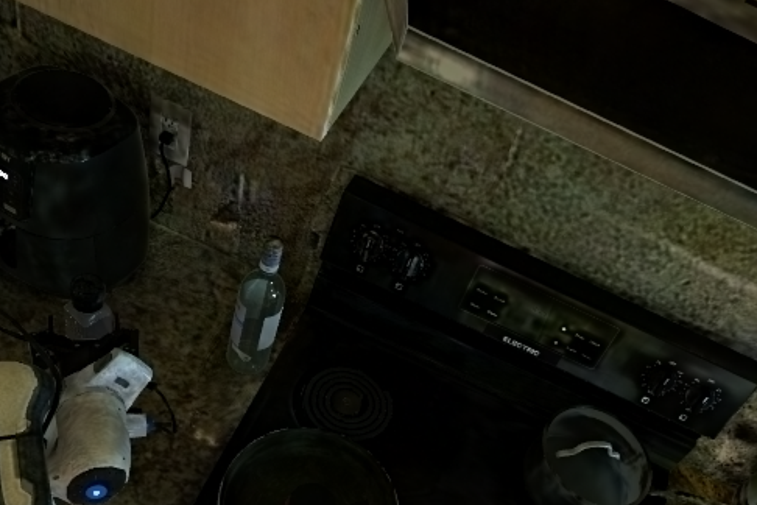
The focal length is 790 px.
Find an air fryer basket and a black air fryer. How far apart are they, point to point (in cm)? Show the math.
Air fryer basket: pixel (45, 264), depth ≈ 129.2 cm
Black air fryer: pixel (31, 172), depth ≈ 116.7 cm
Offset in the image plane ≈ 12.9 cm
Depth offset = 129.2 − 116.7 = 12.5 cm
Total distance = √(offset in the image plane² + depth offset²) = √(12.9² + 12.5²) = 18.0 cm
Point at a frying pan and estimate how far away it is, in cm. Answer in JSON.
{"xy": [299, 449], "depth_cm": 127.8}
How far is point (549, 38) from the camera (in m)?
0.677
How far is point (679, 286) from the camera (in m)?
1.302
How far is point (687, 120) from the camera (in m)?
0.677
